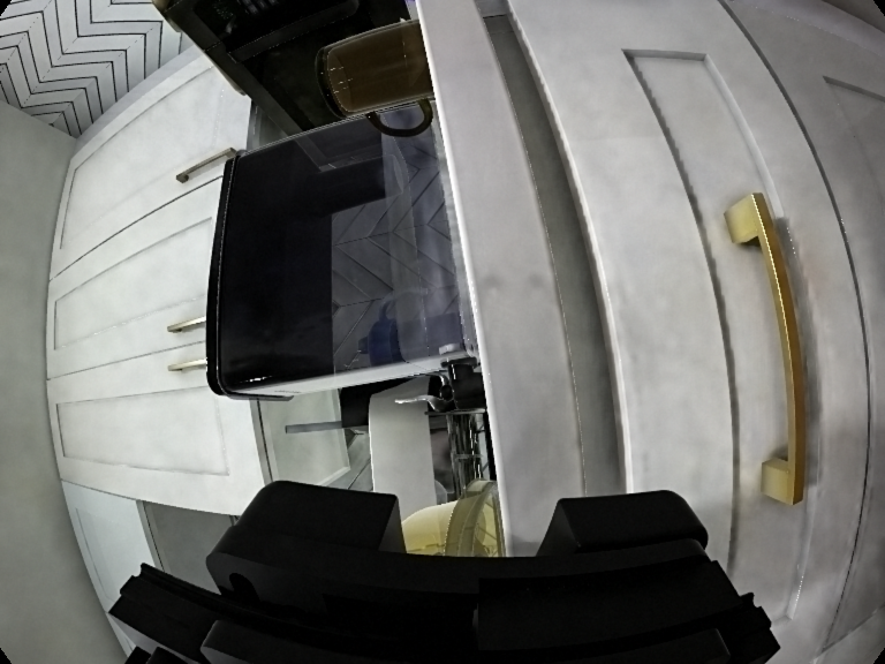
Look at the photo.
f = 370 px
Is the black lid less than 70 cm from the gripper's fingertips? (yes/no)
yes
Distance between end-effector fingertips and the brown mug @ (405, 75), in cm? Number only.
30.4
